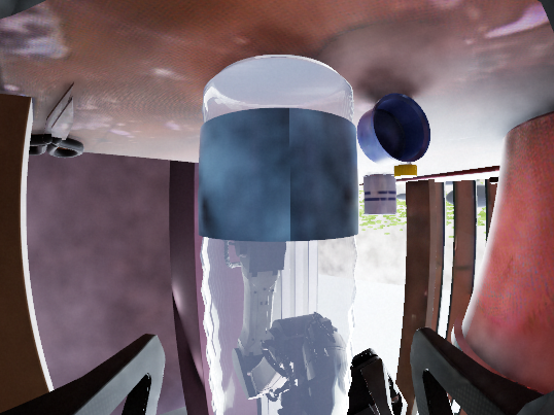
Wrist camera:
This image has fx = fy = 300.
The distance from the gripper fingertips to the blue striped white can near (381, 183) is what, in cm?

38.4 centimetres

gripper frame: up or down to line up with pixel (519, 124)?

up

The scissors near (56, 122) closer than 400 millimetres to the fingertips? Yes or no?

yes

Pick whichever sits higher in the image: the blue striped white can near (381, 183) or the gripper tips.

the blue striped white can near (381, 183)

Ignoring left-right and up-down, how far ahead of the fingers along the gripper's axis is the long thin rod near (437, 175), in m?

0.339 metres

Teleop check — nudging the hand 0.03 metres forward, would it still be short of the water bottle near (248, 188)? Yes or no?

no

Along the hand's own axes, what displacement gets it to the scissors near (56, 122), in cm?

left by 13.1 centimetres, then up by 7.4 centimetres, then forward by 7.1 centimetres

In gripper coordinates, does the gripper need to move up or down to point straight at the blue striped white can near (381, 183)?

down

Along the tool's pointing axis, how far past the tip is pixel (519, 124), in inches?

3.6 inches

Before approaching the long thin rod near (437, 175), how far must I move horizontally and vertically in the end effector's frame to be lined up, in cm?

right by 24.1 centimetres, then down by 4.7 centimetres

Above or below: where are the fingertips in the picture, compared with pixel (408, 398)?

above

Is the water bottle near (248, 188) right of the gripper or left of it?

left

